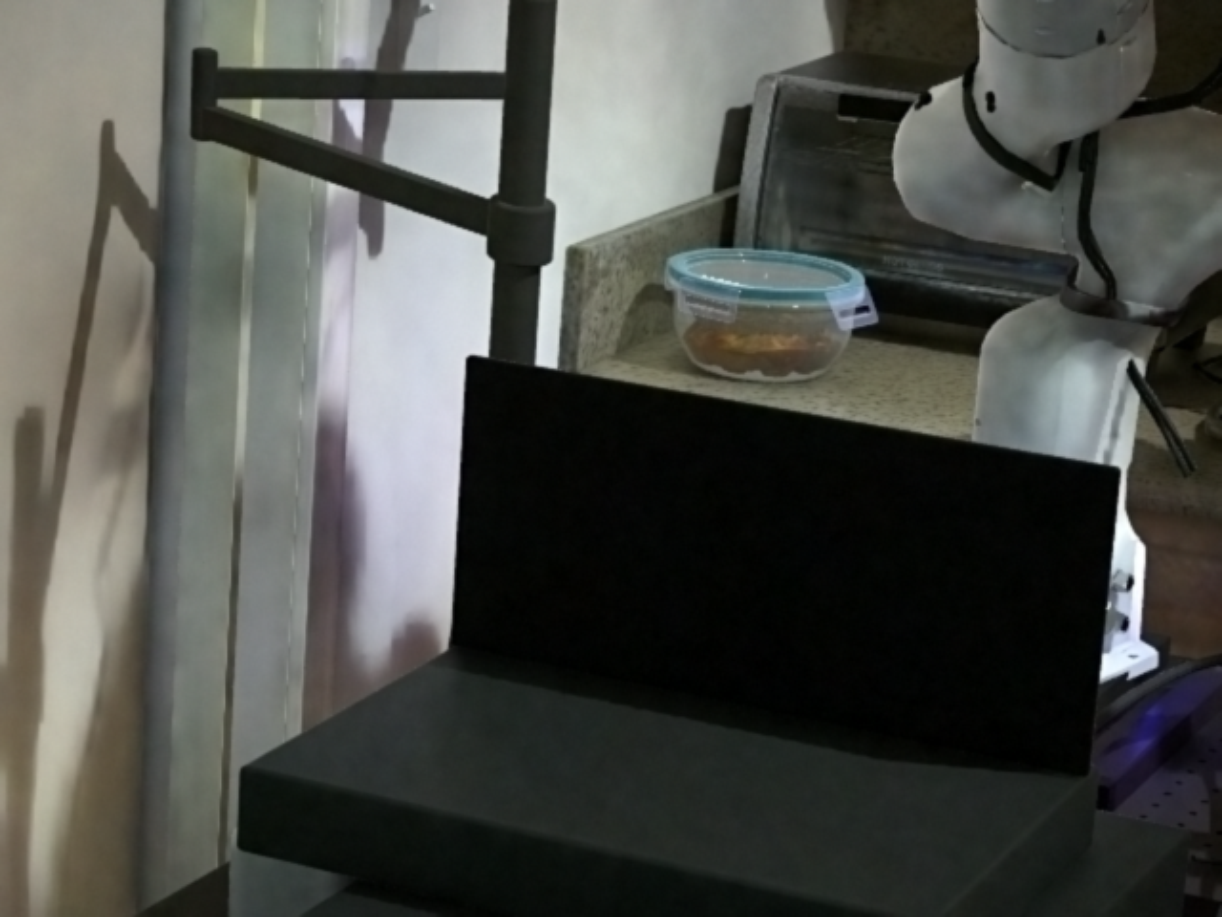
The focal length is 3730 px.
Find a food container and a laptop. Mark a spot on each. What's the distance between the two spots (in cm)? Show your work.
Food container: at (736, 348), depth ≈ 304.4 cm
Laptop: at (900, 663), depth ≈ 212.7 cm
Gap across the image ≈ 21.6 cm
Depth gap = 304.4 - 212.7 = 91.7 cm
Total distance = √(gap across the image² + depth gap²) = √(21.6² + 91.7²) = 94.2 cm
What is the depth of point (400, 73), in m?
2.594
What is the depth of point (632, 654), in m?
2.199
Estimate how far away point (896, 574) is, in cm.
211.6
